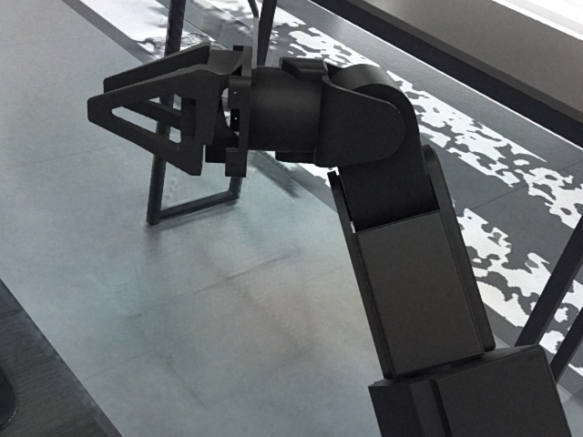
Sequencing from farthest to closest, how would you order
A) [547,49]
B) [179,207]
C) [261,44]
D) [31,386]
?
[179,207]
[261,44]
[547,49]
[31,386]

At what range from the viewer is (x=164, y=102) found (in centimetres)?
188.9

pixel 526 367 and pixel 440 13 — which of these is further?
pixel 440 13

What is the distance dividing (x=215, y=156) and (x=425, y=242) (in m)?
0.151

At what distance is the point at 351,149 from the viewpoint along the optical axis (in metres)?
0.442

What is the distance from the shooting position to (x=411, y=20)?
4.123 ft

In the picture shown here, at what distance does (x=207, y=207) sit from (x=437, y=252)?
1825 mm

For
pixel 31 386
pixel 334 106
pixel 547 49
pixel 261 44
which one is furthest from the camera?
pixel 261 44

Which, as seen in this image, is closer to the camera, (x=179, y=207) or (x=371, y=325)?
(x=371, y=325)

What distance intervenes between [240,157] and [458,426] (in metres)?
0.213

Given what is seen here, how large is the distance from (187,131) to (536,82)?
84.8 cm

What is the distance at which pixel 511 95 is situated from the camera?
1.130 metres

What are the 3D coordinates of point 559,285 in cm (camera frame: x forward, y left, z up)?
(114.9, -45.0, -11.2)

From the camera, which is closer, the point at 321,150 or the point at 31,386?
the point at 321,150

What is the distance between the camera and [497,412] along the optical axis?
43.3 centimetres

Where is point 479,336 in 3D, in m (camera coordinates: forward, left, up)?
(0.448, -0.123, -0.077)

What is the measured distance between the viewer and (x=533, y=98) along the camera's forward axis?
1.104 meters

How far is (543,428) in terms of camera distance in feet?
1.449

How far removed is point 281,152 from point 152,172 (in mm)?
1607

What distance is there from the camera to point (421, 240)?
45.9 cm

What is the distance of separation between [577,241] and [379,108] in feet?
2.614

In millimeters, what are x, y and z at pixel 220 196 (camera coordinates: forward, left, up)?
(2275, 234, 74)

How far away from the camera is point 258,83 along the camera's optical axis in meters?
0.439
